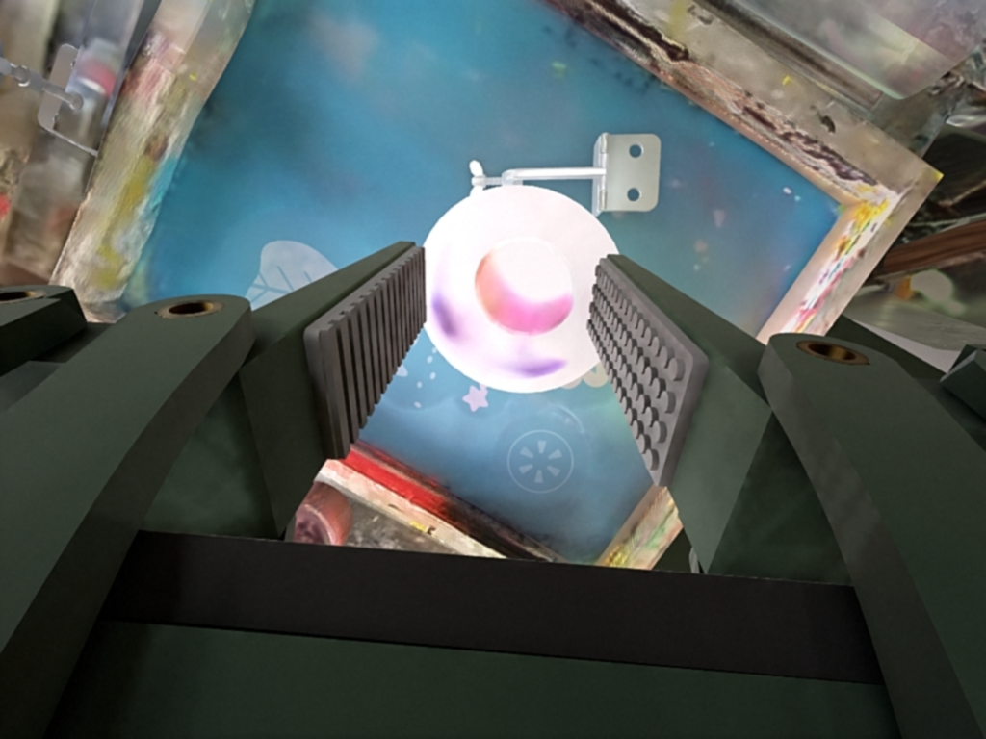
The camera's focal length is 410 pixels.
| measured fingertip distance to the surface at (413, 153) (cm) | 27.8 |
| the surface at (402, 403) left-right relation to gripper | left |
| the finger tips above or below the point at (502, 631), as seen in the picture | above |
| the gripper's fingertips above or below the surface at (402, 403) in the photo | above |
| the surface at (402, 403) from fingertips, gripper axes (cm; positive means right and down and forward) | -9.6, 15.8, 19.9 |
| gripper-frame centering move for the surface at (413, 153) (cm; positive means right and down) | -8.3, -4.2 |
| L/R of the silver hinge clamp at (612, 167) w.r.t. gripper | right |
